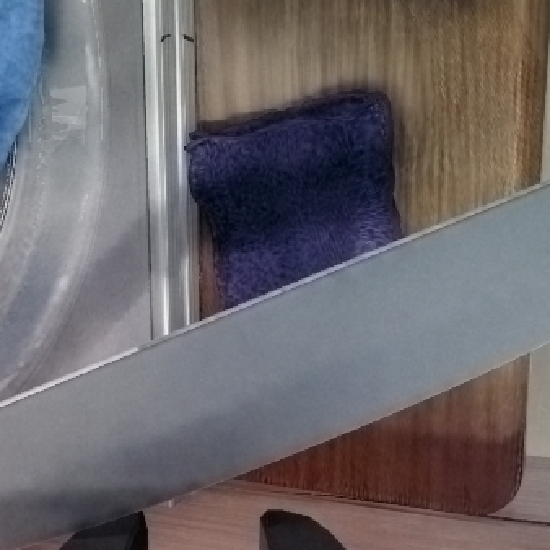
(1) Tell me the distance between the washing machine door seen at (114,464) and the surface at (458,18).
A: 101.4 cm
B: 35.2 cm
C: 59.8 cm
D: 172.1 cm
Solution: B
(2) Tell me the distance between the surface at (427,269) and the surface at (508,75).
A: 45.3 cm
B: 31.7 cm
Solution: B
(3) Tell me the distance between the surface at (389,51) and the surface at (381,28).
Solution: 1.2 cm.
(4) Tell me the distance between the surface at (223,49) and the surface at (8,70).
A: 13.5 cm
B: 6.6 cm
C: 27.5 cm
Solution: A
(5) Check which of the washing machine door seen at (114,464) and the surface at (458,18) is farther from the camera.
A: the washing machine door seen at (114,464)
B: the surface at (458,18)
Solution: B
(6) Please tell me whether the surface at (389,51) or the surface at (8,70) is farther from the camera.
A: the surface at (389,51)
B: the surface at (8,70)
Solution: A
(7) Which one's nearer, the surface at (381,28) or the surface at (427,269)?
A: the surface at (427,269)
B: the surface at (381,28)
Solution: A
